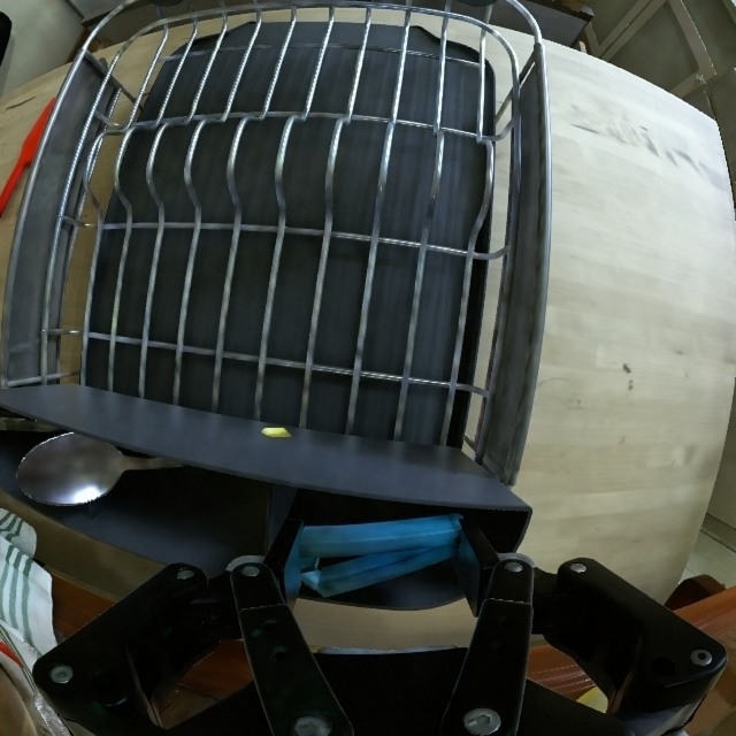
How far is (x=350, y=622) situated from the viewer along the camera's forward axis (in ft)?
0.981

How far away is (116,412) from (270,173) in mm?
192

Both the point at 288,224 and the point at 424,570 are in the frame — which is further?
the point at 288,224

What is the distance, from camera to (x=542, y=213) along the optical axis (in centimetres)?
15.1

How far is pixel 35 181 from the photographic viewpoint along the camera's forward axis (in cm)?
15.5

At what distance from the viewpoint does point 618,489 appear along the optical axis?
28.9 cm

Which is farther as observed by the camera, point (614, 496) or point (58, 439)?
point (614, 496)

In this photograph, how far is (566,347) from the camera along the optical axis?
278 millimetres

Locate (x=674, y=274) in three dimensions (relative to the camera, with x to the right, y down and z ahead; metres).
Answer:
(0.305, -0.093, 0.272)

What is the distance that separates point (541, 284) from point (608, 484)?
25.0 centimetres

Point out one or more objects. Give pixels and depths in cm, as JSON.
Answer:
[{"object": "blue bag clip", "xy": [401, 547], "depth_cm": 12.0}, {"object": "silver spoon", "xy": [68, 475], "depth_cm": 12.7}]

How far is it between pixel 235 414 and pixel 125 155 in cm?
24.0

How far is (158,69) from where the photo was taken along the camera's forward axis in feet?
0.831

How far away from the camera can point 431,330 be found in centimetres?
24.4

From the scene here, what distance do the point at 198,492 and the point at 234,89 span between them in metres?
0.280

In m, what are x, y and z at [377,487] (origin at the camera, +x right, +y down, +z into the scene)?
(0.004, 0.045, 0.135)

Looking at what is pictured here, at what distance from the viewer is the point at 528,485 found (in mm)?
288

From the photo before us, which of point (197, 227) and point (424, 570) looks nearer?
point (424, 570)
